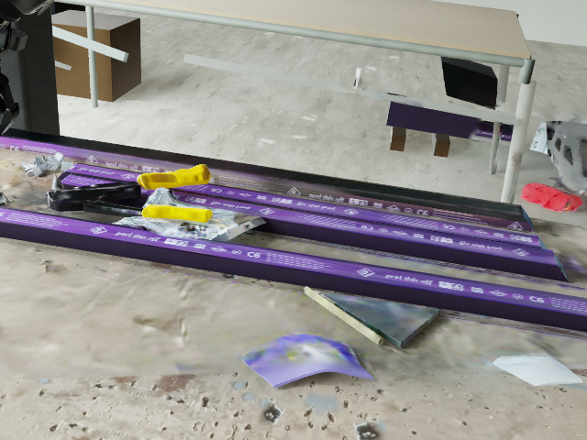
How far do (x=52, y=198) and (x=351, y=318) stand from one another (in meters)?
0.531

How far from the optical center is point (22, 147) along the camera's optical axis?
134.7 cm

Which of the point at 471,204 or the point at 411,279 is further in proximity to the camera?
the point at 471,204

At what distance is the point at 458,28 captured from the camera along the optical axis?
2548 mm

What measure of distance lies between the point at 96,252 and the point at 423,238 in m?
0.518

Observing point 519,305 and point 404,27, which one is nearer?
point 519,305

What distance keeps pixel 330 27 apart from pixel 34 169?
4.564 ft

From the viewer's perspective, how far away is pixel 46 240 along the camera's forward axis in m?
1.019

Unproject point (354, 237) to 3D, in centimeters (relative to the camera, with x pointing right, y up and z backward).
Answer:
(10.0, -2.9, -109.2)

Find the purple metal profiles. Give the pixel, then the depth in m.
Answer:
[323,208], 1.162 m

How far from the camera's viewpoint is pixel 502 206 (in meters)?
1.233

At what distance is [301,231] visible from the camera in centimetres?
110.7

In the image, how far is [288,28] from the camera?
2376 millimetres

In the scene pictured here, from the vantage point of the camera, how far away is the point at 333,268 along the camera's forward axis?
0.979 m

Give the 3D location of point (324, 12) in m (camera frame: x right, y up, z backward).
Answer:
(0.122, 0.825, -2.640)

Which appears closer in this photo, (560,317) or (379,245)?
(560,317)

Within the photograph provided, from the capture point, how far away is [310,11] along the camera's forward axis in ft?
8.633

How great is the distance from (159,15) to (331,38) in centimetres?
67.0

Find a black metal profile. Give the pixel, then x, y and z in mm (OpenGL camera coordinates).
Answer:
(415,197), at (226, 42, -1237)
